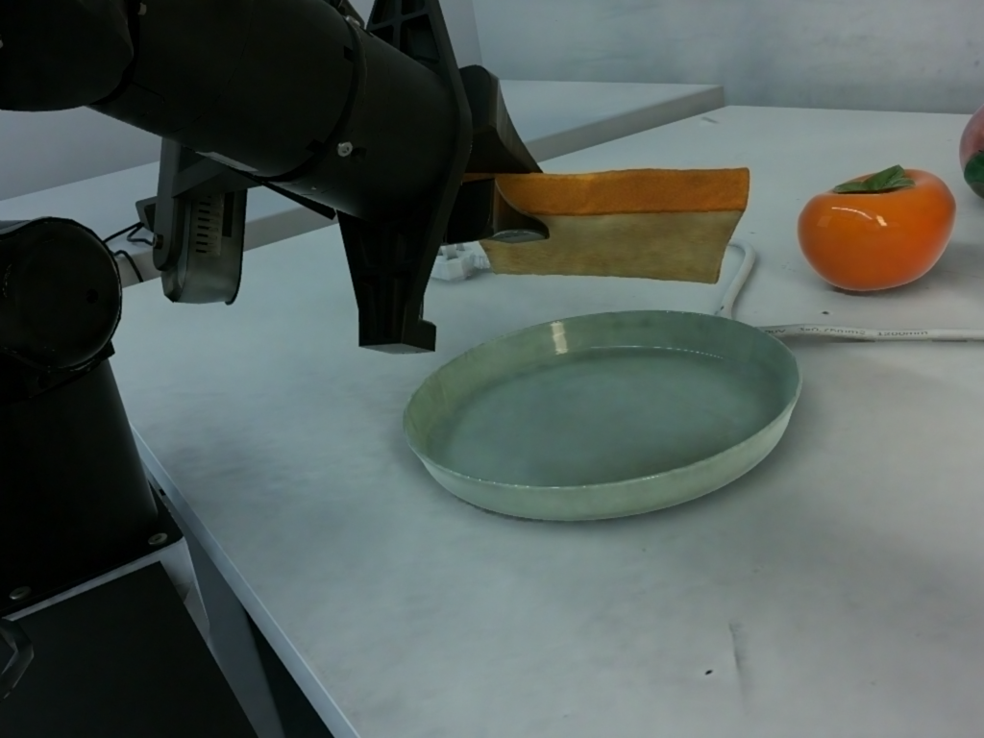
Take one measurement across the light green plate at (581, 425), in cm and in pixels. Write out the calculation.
Real size ≈ 18.0 cm
Edge pixels: (408, 443), (801, 387)
Apparent size = √((801 − 408)² + (443 − 387)²) = 397 px
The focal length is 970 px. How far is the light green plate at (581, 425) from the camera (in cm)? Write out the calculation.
Depth = focal length × real size ÷ apparent size = 970 × 18.0 ÷ 397 = 44.0 cm
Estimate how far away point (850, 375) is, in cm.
46.9
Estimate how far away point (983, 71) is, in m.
0.900
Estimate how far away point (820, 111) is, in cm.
103.8
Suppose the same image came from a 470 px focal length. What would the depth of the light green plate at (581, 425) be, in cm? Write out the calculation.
Depth = focal length × real size ÷ apparent size = 470 × 18.0 ÷ 397 = 21.3 cm
